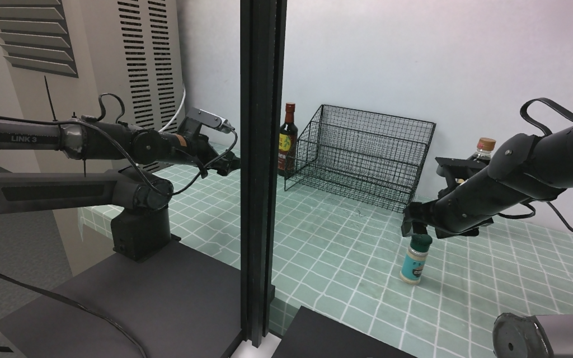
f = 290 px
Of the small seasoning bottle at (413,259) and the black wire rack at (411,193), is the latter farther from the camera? Yes
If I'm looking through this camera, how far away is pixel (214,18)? 1066 mm
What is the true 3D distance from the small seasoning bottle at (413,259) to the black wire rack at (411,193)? 198 mm
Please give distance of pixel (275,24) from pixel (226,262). 466 mm
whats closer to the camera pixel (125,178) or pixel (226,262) Pixel (125,178)
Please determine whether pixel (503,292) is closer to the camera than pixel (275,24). No
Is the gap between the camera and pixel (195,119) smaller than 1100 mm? Yes
